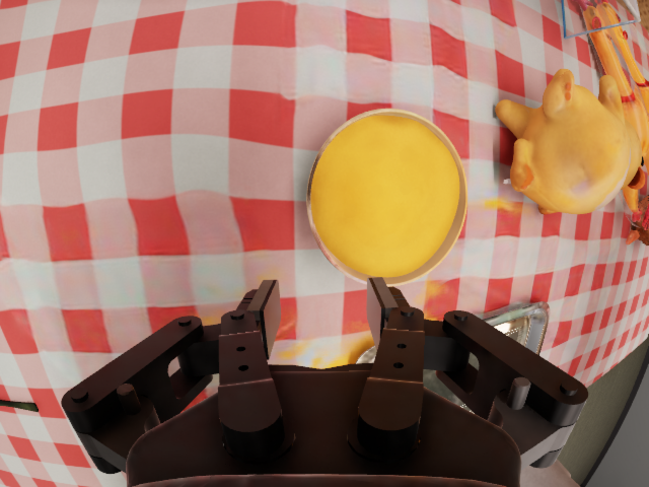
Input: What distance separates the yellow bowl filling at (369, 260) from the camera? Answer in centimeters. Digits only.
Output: 22.0
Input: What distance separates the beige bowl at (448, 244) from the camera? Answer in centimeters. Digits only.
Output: 22.4
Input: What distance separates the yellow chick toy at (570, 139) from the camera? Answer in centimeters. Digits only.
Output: 20.8
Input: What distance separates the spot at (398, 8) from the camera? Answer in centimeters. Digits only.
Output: 23.1
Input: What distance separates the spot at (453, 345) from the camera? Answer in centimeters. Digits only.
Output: 10.1
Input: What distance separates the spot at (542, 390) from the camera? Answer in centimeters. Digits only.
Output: 6.2
